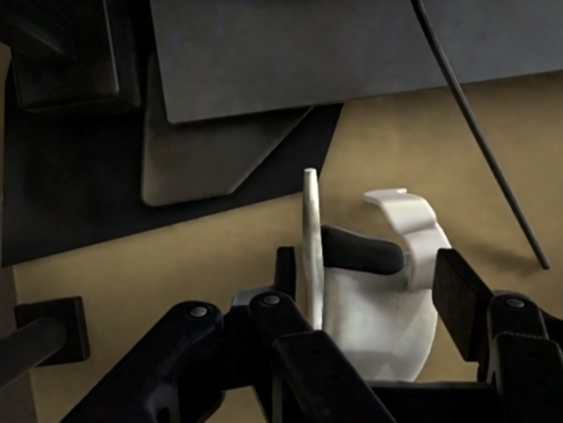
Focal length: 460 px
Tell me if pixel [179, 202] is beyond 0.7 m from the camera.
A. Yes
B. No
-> B
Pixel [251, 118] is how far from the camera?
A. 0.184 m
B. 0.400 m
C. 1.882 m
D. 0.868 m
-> B
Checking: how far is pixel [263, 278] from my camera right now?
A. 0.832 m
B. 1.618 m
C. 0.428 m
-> C
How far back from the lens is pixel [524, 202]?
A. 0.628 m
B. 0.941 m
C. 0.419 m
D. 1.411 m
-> C
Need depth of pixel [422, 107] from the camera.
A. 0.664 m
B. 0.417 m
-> B
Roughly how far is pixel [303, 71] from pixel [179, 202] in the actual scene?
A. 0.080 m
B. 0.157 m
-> B
